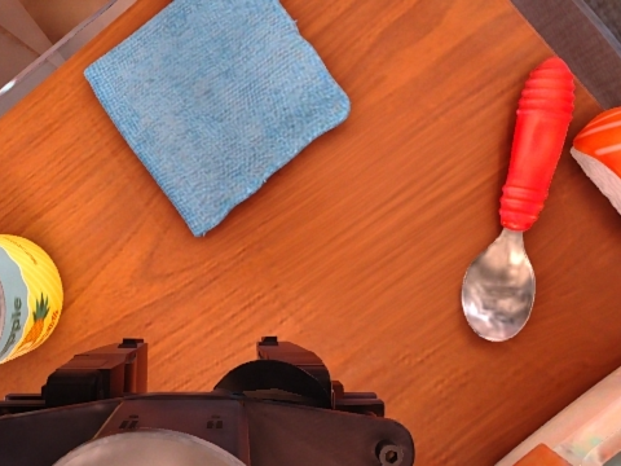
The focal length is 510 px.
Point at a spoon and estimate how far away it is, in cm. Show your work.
Position in the image: (502, 276)
Edge pixels: (486, 339), (557, 57)
Size in the image = sqrt((557 - 486)^2 + (339 - 57)^2) = 291 px
Real size ≈ 13.4 cm
Distance = focal length * real size / size in the image = 510 * 13.4 / 291 = 23.5 cm
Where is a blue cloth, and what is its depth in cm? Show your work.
Position in the image: (183, 84)
Edge pixels: (138, 156), (298, 33)
Size in the image = sqrt((298 - 138)^2 + (156 - 33)^2) = 202 px
Real size ≈ 10.0 cm
Distance = focal length * real size / size in the image = 510 * 10.0 / 202 = 25.2 cm
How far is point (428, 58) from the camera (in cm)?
24.8
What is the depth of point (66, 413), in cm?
11.0
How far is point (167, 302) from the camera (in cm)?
26.1
